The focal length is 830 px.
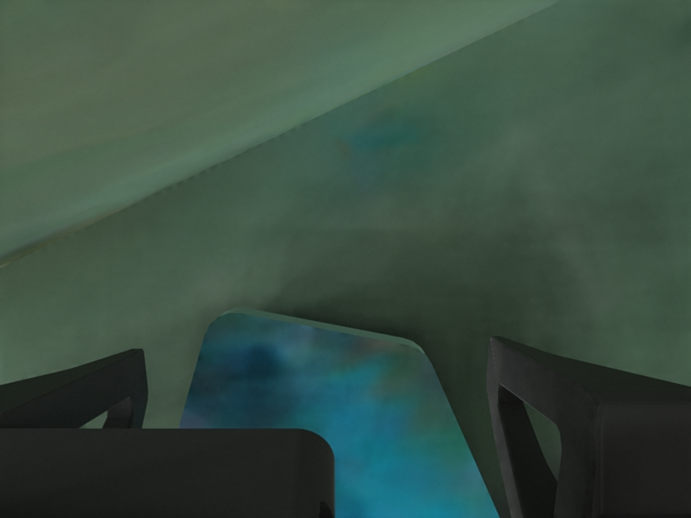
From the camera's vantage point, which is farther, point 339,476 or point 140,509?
point 339,476

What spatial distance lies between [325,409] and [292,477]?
0.098m

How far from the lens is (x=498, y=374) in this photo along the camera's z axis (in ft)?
0.637

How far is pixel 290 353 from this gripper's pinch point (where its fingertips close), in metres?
0.008

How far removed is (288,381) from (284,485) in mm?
99

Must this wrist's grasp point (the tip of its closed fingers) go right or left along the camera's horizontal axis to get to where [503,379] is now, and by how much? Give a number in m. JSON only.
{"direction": "right", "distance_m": 0.043}

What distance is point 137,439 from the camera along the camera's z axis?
0.126 meters

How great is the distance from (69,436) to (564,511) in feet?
0.279

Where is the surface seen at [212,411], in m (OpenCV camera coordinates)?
(-0.034, 0.039, 0.214)

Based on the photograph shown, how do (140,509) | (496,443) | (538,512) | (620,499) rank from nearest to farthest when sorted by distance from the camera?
(140,509), (620,499), (538,512), (496,443)

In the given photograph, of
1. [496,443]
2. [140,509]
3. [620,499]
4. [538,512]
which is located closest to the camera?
[140,509]

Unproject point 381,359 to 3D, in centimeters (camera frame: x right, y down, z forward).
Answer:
(0.9, 2.6, 21.2)

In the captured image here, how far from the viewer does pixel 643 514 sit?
5.39 inches

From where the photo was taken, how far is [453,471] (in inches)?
8.43

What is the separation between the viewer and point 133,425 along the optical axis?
196mm

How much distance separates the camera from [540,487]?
7.06 inches

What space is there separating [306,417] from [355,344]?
0.075 ft

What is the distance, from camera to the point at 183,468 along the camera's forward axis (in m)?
0.121

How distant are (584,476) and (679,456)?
1.5 centimetres

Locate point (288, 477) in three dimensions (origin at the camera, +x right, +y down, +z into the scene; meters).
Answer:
(-0.008, 0.031, 0.116)

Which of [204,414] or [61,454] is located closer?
[61,454]

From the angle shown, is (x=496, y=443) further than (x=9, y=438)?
Yes

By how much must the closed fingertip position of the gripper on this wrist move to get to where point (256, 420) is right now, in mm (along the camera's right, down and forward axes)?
(-16, 15, 6)

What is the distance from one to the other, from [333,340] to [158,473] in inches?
3.76

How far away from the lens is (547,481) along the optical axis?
0.180 meters

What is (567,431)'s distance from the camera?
144 mm
